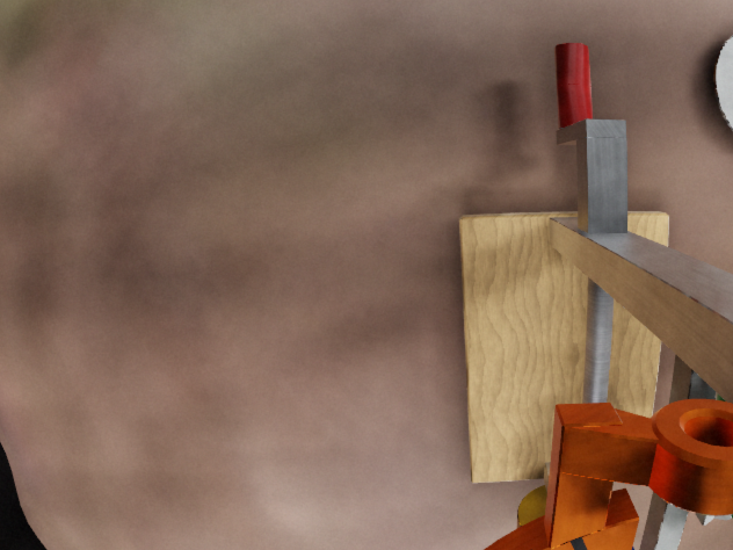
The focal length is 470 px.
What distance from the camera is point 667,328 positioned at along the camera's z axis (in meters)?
0.086

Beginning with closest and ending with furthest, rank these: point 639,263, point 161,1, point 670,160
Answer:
point 639,263
point 670,160
point 161,1

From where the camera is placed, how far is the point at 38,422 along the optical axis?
342 mm

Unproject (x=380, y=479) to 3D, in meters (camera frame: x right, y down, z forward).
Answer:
(0.006, 0.133, 0.289)

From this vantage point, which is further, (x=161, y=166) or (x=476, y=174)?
(x=161, y=166)

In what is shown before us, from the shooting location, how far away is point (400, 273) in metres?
0.256

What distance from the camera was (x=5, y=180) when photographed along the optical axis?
297 mm

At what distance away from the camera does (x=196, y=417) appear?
30.0 cm

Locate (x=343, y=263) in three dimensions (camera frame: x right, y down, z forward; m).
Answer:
(-0.013, -0.006, 0.260)

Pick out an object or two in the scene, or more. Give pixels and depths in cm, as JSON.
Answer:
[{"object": "crank", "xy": [597, 143], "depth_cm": 15.2}]

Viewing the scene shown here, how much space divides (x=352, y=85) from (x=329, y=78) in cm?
1.3

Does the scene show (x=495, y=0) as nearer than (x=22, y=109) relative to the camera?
Yes

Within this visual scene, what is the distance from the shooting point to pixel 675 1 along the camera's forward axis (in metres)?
0.192

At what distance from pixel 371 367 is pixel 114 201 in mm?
199

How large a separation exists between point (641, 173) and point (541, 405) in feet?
0.463

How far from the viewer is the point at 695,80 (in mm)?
200

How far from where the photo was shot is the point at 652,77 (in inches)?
8.10

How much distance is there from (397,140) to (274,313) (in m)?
0.121
